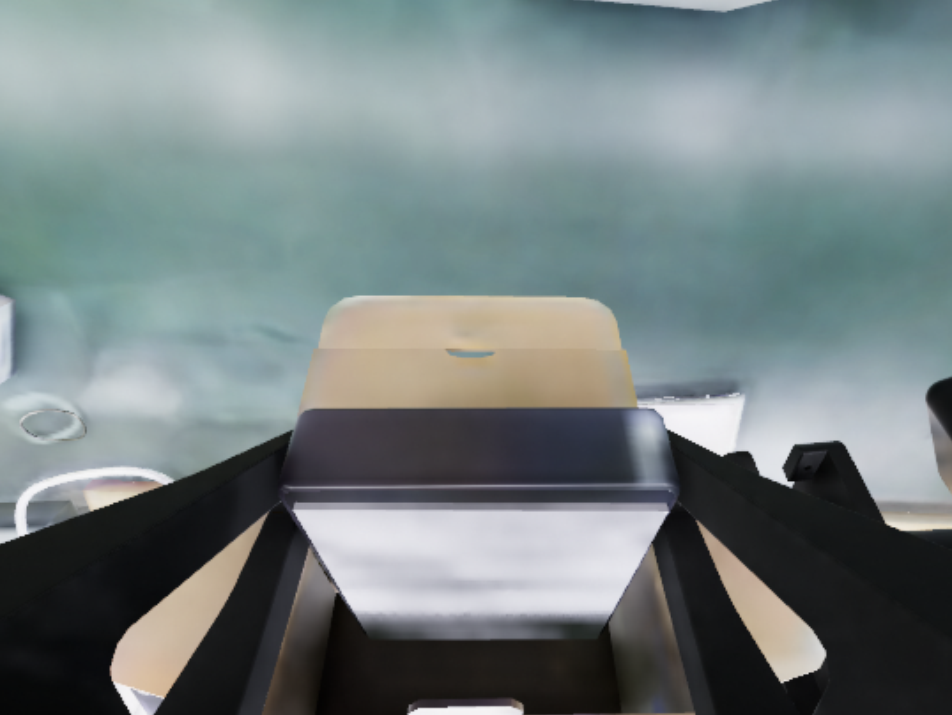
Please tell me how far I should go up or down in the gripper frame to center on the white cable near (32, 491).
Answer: Down: 132 mm.
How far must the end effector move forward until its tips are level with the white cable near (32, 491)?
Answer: 136 mm.
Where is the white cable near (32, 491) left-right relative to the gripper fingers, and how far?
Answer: Left: 255 mm.
